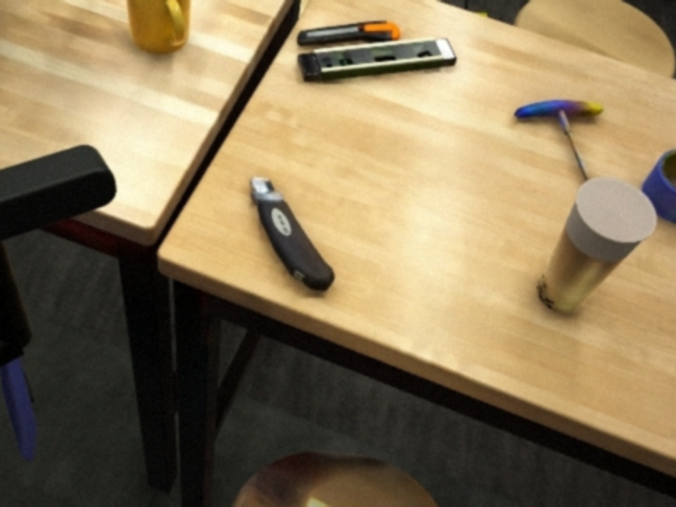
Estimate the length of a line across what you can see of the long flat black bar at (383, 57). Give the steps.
True size ≈ 22.3 cm
Endpoints: (298, 67), (452, 50)
Size in pixels = √((452 − 298)² + (67 − 50)²) = 155 px
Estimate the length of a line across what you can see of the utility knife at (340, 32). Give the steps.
True size ≈ 15.0 cm
Endpoints: (297, 35), (399, 30)
Size in pixels = √((399 − 297)² + (35 − 30)²) = 102 px
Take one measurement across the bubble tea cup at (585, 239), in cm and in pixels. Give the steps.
True size ≈ 7.2 cm
Endpoints: (566, 221), (615, 268)
Size in pixels = √((615 − 566)² + (268 − 221)²) = 68 px
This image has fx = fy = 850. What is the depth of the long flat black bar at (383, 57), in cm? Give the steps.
Depth = focal length × true size ÷ size in pixels = 850 × 22.3 ÷ 155 = 122.3 cm
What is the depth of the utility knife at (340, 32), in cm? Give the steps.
Depth = focal length × true size ÷ size in pixels = 850 × 15.0 ÷ 102 = 125.0 cm
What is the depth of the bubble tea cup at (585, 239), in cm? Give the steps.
Depth = focal length × true size ÷ size in pixels = 850 × 7.2 ÷ 68 = 90.0 cm
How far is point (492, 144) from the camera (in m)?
1.12
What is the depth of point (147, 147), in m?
1.06
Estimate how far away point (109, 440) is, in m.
1.87
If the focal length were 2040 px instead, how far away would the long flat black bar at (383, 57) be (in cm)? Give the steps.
Depth = focal length × true size ÷ size in pixels = 2040 × 22.3 ÷ 155 = 293.5 cm
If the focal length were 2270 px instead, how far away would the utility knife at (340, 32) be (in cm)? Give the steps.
Depth = focal length × true size ÷ size in pixels = 2270 × 15.0 ÷ 102 = 333.8 cm
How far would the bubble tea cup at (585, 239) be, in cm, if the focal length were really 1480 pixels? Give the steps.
Depth = focal length × true size ÷ size in pixels = 1480 × 7.2 ÷ 68 = 156.7 cm
